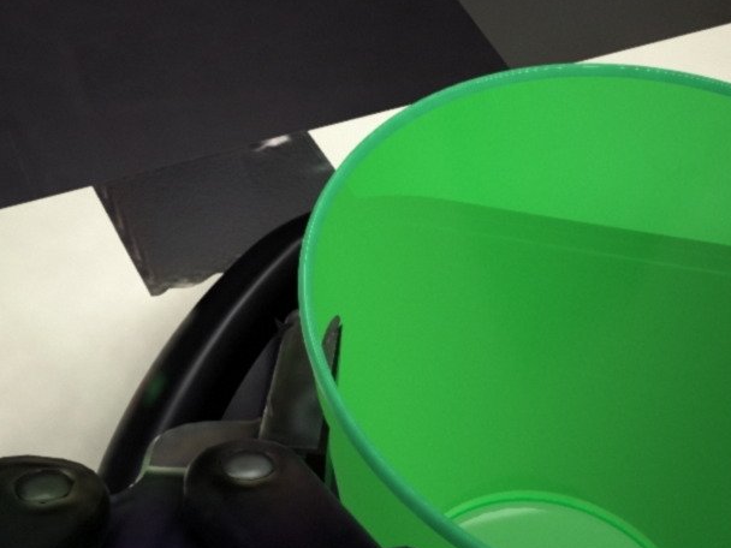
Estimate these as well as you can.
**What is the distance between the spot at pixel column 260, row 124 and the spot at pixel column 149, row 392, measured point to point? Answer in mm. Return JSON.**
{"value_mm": 168}

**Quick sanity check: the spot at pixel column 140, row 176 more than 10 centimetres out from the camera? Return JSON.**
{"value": true}

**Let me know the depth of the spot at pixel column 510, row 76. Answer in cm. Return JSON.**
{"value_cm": 16.2}

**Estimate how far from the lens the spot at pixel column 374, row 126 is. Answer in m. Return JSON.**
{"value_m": 0.292}

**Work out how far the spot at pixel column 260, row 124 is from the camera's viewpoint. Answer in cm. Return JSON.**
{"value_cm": 35.6}

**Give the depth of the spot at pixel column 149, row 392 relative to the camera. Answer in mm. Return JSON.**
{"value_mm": 198}

